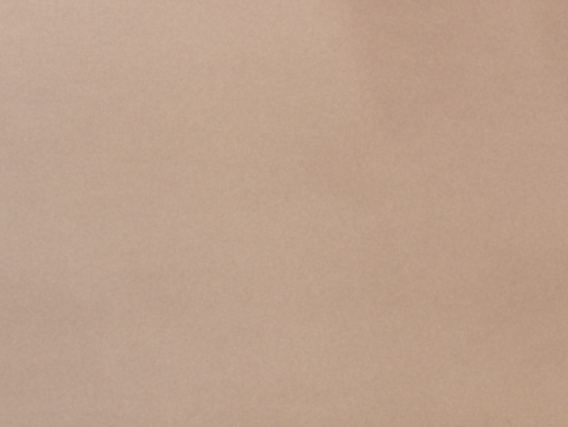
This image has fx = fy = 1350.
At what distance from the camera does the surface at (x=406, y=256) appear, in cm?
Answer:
30.1 centimeters.
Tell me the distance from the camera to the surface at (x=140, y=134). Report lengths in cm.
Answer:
29.3 centimeters.
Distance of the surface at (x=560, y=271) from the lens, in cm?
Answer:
30.3 centimeters.
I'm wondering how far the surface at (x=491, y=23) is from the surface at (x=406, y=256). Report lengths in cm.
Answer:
5.4 centimeters.
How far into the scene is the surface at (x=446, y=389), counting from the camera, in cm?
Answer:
30.8 centimeters.
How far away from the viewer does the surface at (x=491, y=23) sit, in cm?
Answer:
29.1 centimeters.
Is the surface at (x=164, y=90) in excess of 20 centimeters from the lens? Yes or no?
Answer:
Yes.
